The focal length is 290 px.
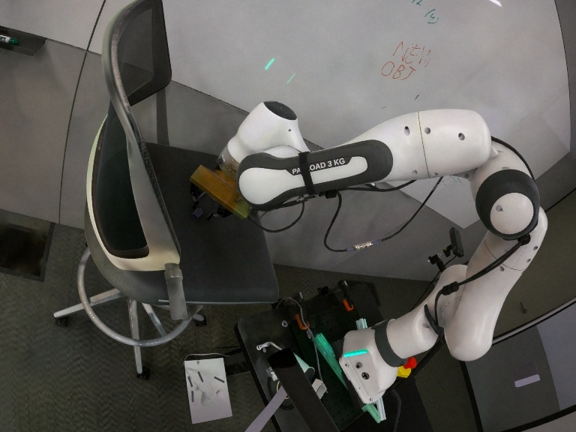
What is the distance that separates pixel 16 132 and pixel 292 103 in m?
0.971

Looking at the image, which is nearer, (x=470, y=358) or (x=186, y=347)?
(x=470, y=358)

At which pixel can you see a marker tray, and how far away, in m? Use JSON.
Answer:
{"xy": [30, 47], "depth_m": 0.456}

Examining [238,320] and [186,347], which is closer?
[238,320]

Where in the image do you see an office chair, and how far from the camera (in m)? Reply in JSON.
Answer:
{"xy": [123, 220], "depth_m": 0.352}

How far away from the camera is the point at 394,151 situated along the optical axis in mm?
398

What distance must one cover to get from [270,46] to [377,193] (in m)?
0.958

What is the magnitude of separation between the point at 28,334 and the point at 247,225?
1019 mm

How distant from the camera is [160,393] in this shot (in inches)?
40.10

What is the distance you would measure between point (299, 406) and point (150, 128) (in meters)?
0.885

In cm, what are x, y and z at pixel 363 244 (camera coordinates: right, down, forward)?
(17.2, 6.6, 65.2)

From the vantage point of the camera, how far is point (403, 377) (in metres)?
0.848

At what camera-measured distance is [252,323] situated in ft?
2.208

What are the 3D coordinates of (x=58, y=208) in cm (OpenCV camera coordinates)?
(-101.5, -3.5, 101.9)

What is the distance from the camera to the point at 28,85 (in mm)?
566

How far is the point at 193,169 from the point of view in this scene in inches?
31.77

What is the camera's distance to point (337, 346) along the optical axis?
0.727 metres

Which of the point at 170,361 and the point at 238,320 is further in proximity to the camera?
the point at 170,361

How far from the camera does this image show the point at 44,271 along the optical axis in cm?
95.0
